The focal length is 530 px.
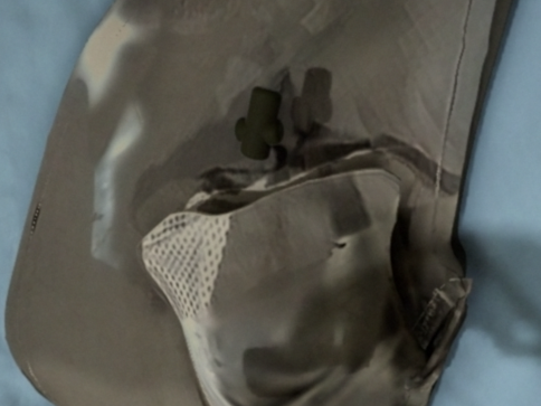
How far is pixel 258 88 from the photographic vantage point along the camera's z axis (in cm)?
16.2

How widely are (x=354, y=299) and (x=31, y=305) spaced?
0.169 meters

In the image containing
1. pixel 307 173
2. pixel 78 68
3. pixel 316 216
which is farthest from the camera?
pixel 78 68

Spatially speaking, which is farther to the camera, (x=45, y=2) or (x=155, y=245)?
(x=45, y=2)

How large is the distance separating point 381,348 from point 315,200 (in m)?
0.057

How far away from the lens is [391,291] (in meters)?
0.176

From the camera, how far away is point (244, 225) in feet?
0.563

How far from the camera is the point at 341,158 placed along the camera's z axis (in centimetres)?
18.5

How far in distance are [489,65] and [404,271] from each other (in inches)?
2.71

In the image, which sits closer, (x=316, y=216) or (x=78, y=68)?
(x=316, y=216)

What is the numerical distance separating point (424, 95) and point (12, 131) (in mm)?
191

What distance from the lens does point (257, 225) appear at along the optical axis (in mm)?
170

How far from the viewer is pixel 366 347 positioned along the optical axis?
0.172m

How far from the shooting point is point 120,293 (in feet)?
0.772

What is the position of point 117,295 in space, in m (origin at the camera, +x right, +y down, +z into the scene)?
(-0.069, 0.043, 0.236)

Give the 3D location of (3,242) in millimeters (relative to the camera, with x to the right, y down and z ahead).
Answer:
(-151, 23, 299)

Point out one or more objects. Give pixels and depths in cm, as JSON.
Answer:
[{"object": "hat", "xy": [286, 230], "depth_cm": 16.8}]

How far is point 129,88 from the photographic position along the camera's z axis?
0.719ft
